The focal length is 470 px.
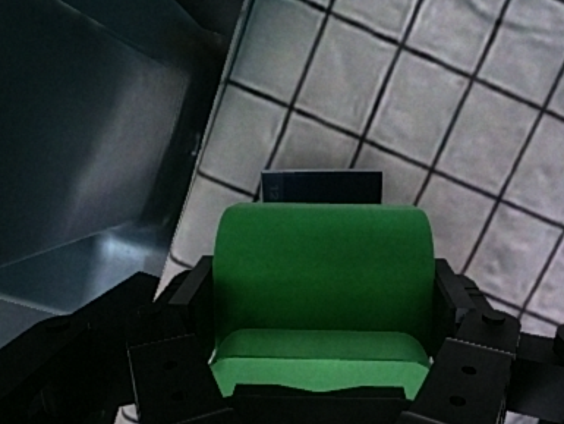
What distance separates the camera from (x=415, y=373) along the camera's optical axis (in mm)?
110

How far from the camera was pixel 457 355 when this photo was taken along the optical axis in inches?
3.15

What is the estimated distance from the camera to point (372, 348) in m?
0.12

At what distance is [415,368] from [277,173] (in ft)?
0.37

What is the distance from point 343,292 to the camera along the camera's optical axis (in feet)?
0.42

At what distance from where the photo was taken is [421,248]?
129mm

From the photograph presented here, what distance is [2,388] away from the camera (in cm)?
8.4

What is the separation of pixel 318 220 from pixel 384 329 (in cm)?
3.7

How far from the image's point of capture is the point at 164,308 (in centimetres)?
11.2

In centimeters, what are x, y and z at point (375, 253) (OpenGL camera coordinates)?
(2.7, -1.2, -13.0)

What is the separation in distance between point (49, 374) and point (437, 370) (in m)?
0.07

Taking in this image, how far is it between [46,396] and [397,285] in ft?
0.29

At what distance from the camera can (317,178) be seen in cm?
20.1

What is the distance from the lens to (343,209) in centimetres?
14.6

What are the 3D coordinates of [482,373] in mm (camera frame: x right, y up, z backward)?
(34, -27, -75)

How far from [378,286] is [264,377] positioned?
0.130ft

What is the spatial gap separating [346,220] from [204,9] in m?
0.48

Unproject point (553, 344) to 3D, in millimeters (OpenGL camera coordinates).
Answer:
(61, -30, -100)
